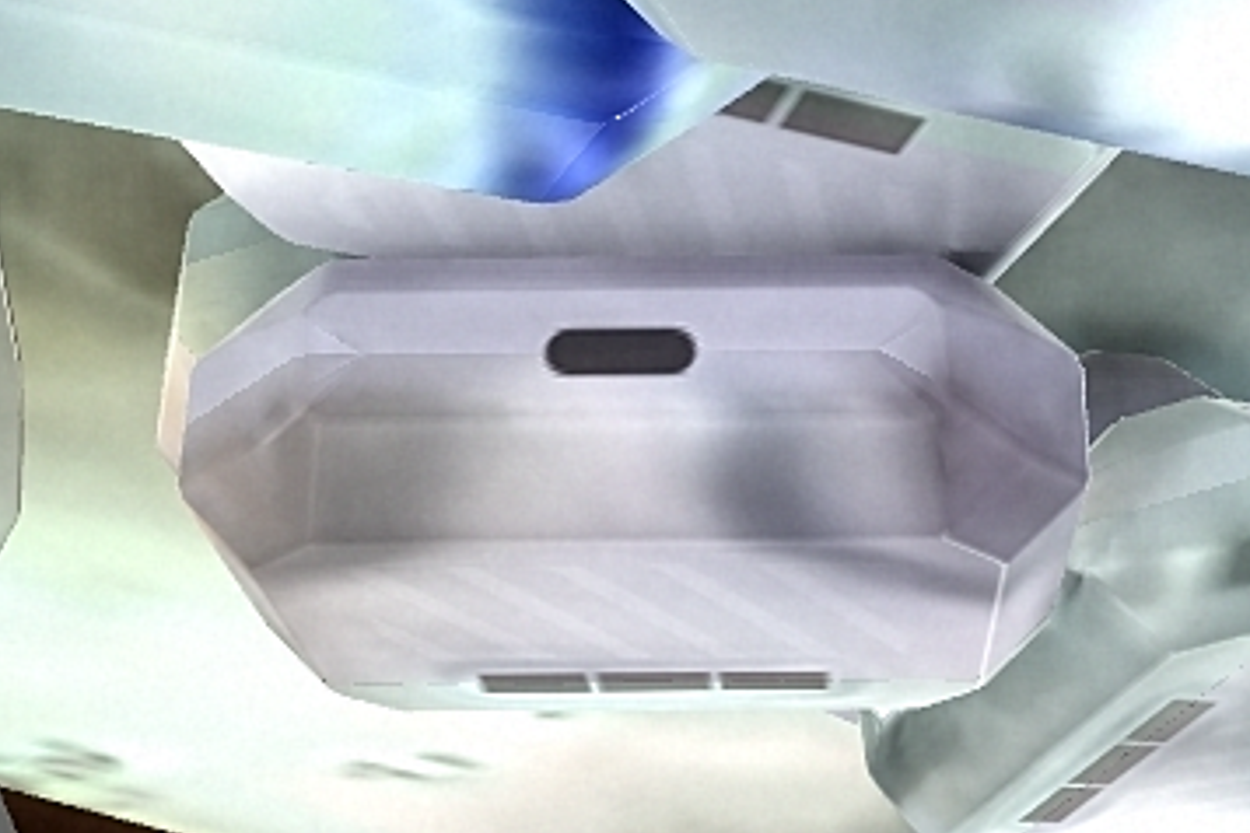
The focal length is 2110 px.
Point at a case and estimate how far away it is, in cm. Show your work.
Position in the image: (502, 533)
Edges: (179, 487), (1088, 480)
Size in pixels = √((1088 − 179)² + (487 − 480)²) = 909 px
True size ≈ 5.7 cm
Distance from the camera = focal length × true size / size in pixels = 2110 × 5.7 / 909 = 13.2 cm
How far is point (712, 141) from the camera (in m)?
0.124
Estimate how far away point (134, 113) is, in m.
0.093
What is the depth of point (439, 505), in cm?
12.8
